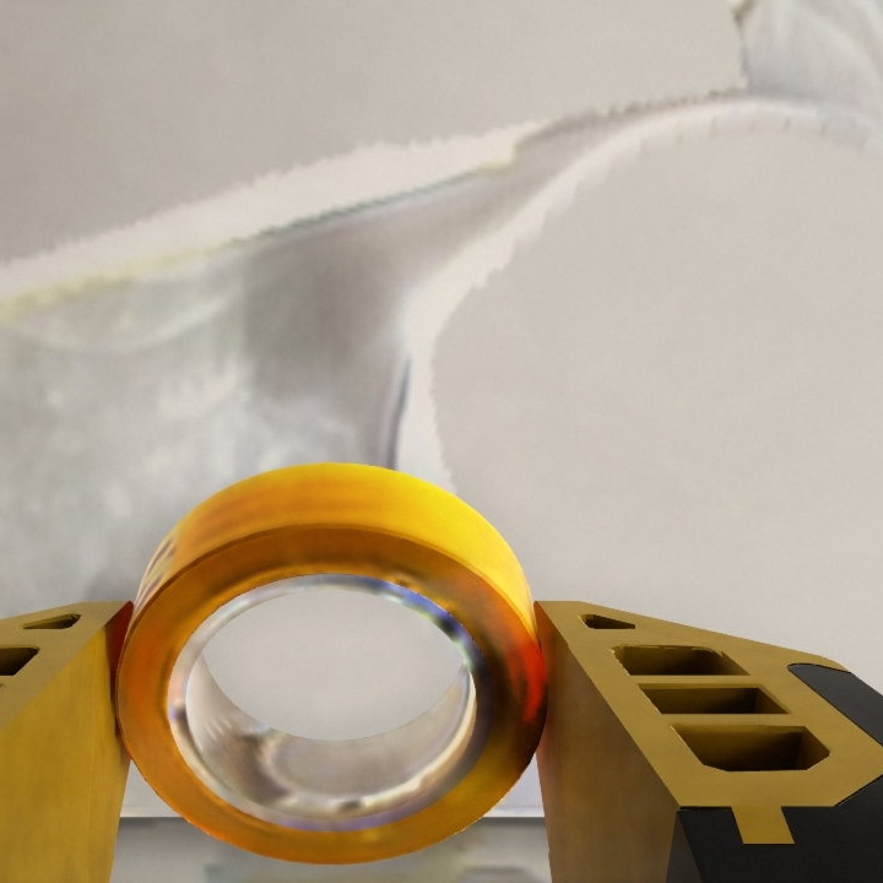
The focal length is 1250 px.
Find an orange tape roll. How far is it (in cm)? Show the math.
Position in the image: (234, 805)
Edge pixels: (119, 663), (544, 663)
Span in pixels = 544 - 119 = 425 px
Real span: about 4.6 cm
Depth = focal length * real span / span in pixels = 1250 * 4.6 / 425 = 13.5 cm
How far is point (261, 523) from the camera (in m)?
0.129
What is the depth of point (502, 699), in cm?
13.8
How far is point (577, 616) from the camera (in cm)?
13.8
